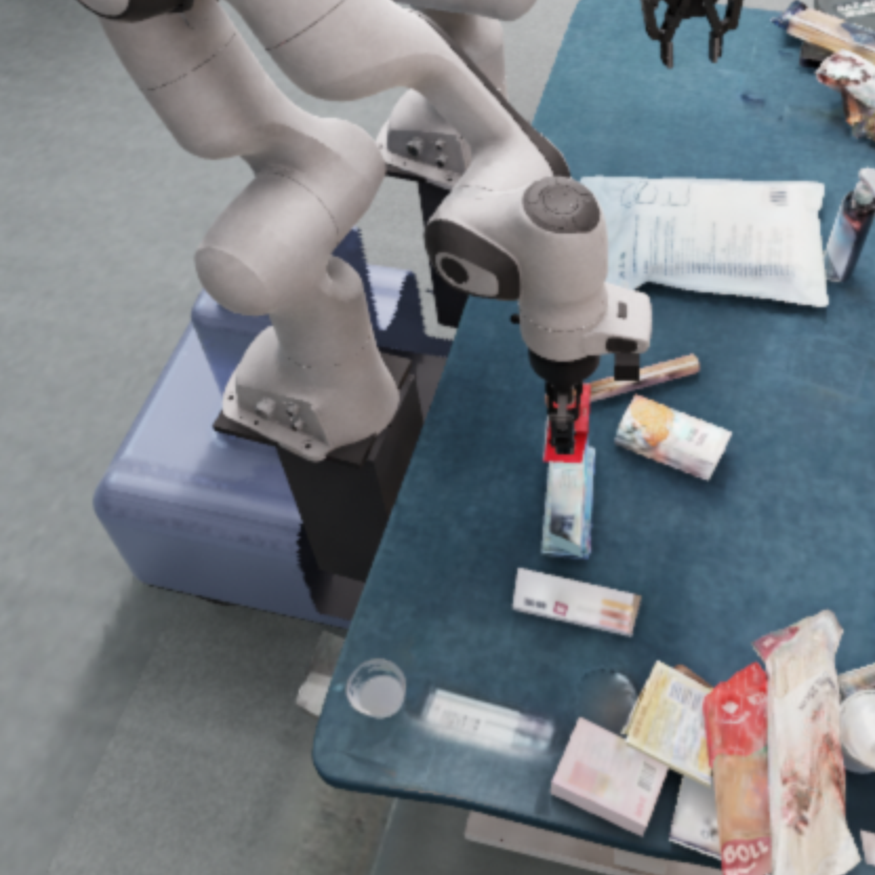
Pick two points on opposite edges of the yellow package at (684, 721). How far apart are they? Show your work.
Physical size ≈ 9.1 cm
Edges: (663, 765), (702, 686)
Size in pixels = √((702 − 663)² + (765 − 686)²) = 88 px
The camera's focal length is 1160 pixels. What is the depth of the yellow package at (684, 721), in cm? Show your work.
Depth = focal length × physical size ÷ size in pixels = 1160 × 9.1 ÷ 88 = 120.0 cm
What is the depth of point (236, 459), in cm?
186.2
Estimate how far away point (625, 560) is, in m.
1.329
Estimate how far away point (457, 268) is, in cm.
109.1
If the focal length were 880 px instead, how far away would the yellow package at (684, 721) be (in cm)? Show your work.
Depth = focal length × physical size ÷ size in pixels = 880 × 9.1 ÷ 88 = 91.0 cm
